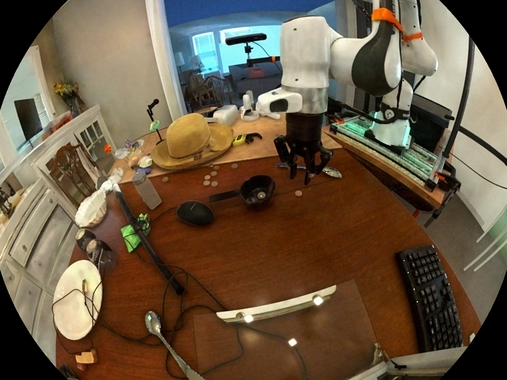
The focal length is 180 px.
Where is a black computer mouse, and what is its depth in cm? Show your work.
Location: (199, 213)
Edges: (192, 224), (199, 201)
Apparent span = √((199 - 192)² + (224 - 201)²) = 24 px
Real span ≈ 5.9 cm
Depth = focal length · real span / apparent span = 180 · 5.9 / 24 = 44.2 cm
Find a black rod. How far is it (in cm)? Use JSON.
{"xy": [147, 244], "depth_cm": 35.4}
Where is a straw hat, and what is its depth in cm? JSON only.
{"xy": [214, 139], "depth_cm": 75.5}
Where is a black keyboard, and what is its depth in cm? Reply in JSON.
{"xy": [431, 292], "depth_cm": 19.3}
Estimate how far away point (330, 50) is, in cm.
23.5
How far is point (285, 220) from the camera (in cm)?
40.9
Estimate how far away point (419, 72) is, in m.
0.317
